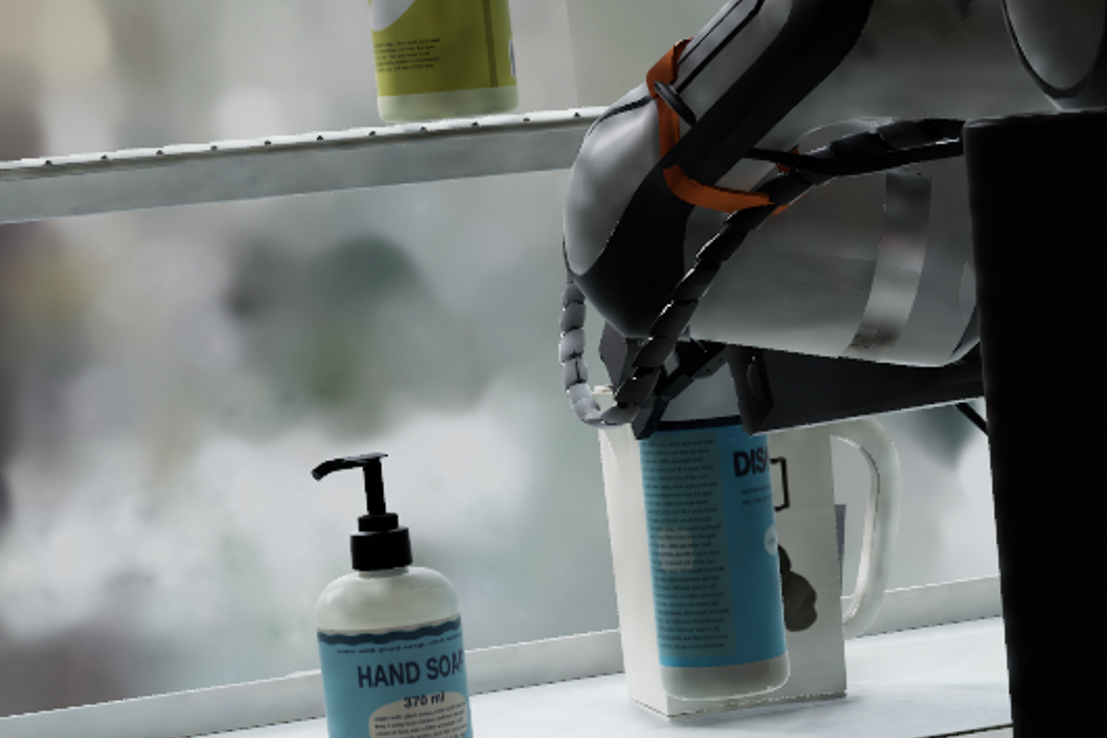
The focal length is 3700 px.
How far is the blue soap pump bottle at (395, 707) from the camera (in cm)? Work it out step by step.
Real span ≈ 6.7 cm
Opposite edges: (325, 715), (468, 699)
Span in the image = √((468 − 325)² + (715 − 699)²) = 144 px
Depth = focal length × real span ÷ span in the image = 3700 × 6.7 ÷ 144 = 172.2 cm
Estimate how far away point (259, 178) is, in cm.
180.9
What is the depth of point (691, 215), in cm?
140.7
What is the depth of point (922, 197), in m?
1.456
